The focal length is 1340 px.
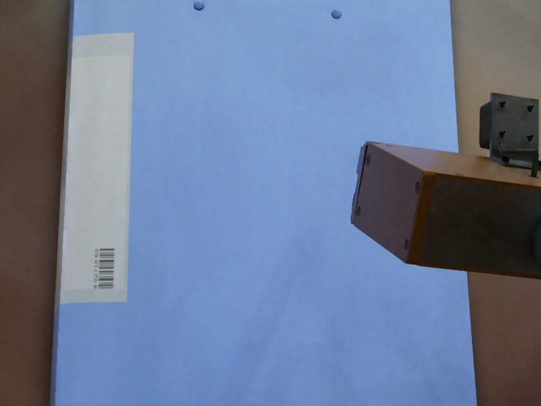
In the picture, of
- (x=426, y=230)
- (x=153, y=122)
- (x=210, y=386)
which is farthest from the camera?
(x=153, y=122)

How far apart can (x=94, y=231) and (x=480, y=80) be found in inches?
10.35

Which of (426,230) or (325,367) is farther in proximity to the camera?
(325,367)

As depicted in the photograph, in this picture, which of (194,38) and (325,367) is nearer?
(325,367)

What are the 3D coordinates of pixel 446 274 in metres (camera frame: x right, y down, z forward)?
(0.104, 0.042, 0.795)

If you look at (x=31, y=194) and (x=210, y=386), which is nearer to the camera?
(x=210, y=386)

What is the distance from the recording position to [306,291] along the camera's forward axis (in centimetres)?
78.1

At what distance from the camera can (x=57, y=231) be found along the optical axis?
79.8 centimetres

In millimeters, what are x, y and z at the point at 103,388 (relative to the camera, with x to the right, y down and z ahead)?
(-93, 102, 744)

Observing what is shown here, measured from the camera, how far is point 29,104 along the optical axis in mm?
828

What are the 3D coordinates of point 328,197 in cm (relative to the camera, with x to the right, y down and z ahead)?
(3.5, -0.4, 80.2)

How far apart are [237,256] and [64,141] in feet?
0.43

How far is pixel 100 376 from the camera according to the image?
0.75 meters

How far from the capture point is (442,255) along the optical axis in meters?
0.61

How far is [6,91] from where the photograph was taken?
0.83 m

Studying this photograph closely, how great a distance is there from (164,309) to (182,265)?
0.03m

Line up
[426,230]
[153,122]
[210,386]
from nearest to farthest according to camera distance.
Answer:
[426,230] → [210,386] → [153,122]

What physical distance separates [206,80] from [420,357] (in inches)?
8.26

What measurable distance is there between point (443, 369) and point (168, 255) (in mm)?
172

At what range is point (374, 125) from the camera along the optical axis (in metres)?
0.82

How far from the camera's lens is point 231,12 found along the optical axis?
2.735ft

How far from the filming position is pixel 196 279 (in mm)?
771

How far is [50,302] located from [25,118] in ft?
0.39
